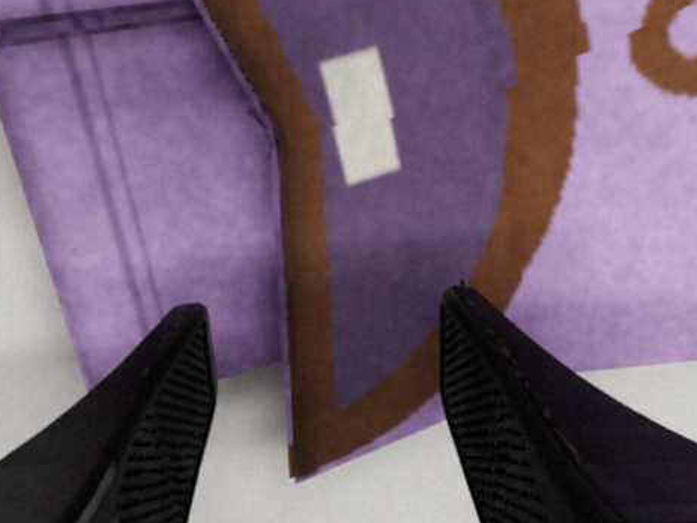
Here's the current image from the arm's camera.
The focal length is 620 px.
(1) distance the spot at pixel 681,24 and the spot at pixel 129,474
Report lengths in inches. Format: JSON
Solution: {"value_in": 4.9}
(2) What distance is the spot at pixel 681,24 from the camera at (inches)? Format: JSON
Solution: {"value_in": 4.7}
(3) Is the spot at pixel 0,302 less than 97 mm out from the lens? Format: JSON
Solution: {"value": false}
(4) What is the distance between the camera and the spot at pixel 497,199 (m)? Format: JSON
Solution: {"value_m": 0.140}
